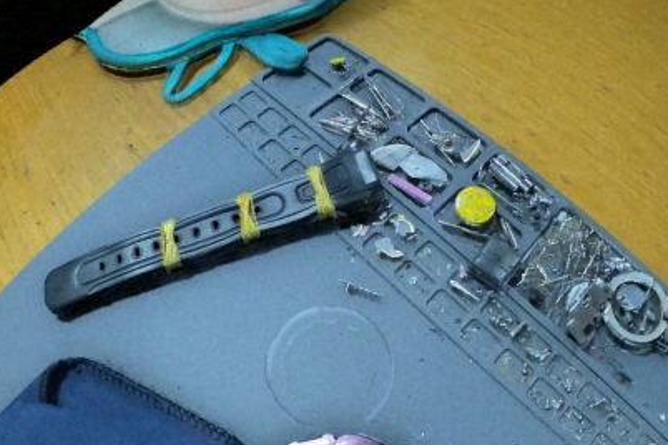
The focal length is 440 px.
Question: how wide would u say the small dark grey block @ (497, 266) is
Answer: About 14 mm.

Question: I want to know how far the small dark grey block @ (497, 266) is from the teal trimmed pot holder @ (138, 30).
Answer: About 217 mm.

